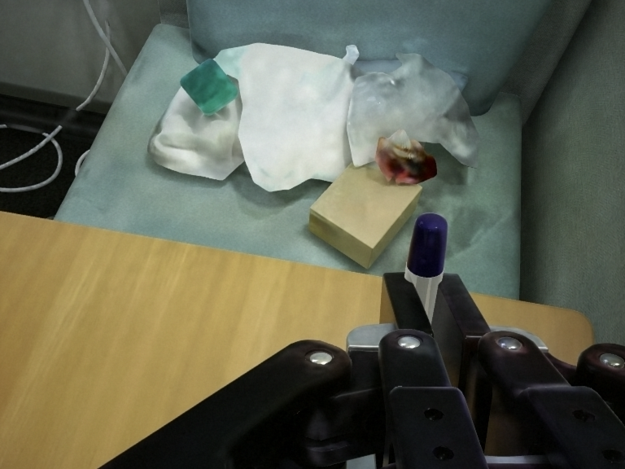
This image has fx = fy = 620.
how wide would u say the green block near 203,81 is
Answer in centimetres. 5.4 centimetres
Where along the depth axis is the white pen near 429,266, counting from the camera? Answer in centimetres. 15.5 centimetres
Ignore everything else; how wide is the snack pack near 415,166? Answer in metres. 0.061 metres
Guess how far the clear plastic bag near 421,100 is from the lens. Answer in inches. 31.4 inches
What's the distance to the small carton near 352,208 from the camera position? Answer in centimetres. 77.1 centimetres
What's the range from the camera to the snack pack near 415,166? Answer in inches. 30.4 inches
